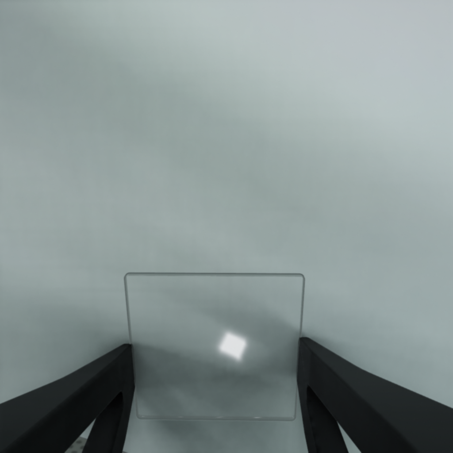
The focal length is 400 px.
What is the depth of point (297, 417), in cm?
13.0
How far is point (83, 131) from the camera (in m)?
0.102
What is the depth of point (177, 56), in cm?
9.6
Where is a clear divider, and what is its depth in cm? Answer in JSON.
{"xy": [222, 326], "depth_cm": 11.6}
